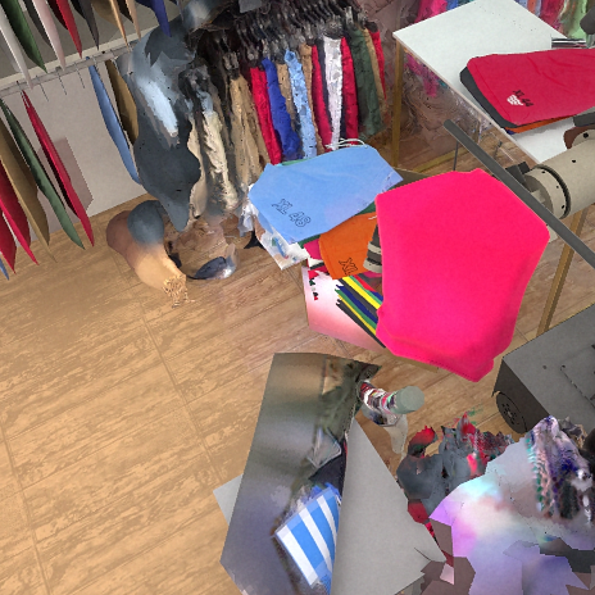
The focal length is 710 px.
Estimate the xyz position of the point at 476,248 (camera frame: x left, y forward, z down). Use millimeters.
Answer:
(-301, 1171, -83)

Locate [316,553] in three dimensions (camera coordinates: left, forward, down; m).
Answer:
(-0.044, 1.640, 0.563)

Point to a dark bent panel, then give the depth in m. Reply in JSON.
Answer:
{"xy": [289, 590], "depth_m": 1.602}

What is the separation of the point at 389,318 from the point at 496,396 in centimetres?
89.4

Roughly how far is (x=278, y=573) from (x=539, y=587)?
0.547 m

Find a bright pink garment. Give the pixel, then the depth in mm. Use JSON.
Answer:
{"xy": [441, 234], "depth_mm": 1175}

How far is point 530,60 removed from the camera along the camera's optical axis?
2.089m

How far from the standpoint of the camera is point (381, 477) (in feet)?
5.878

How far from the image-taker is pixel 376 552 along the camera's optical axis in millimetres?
1696

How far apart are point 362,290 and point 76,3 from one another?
115.1 cm

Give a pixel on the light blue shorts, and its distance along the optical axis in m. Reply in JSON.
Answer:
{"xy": [305, 199], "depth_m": 2.143}

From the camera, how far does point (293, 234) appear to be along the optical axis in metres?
2.069

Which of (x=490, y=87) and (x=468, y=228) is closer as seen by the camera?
(x=468, y=228)

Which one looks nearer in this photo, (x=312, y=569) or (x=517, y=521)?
(x=517, y=521)

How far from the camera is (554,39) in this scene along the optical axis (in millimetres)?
2157

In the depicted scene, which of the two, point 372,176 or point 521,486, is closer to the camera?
point 521,486

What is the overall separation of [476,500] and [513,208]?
0.618 meters

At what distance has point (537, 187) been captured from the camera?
133.0 cm

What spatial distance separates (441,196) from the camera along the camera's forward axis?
1.137 m

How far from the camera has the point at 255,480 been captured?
1745mm
